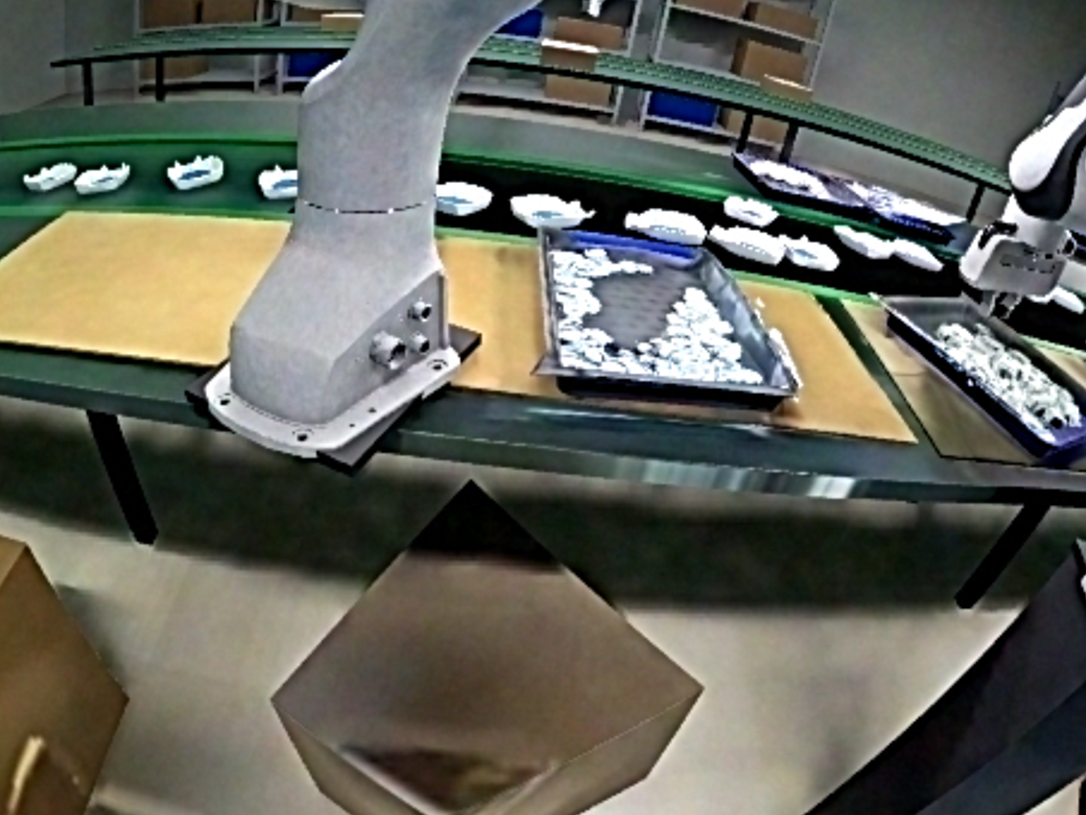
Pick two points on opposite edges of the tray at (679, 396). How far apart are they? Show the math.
Actual size: about 20.3 cm
Edge pixels: (556, 384), (780, 402)
Size in pixels = sqrt((780 - 556)^2 + (402 - 384)^2) = 225 px
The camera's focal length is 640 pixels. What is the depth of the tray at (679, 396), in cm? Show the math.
Depth = focal length * actual size / size in pixels = 640 * 20.3 / 225 = 57.7 cm
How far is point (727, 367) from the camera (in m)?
0.617
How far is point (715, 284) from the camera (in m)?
0.760
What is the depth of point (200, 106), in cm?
122.9
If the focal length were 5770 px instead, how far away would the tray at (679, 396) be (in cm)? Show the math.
Depth = focal length * actual size / size in pixels = 5770 * 20.3 / 225 = 520.6 cm
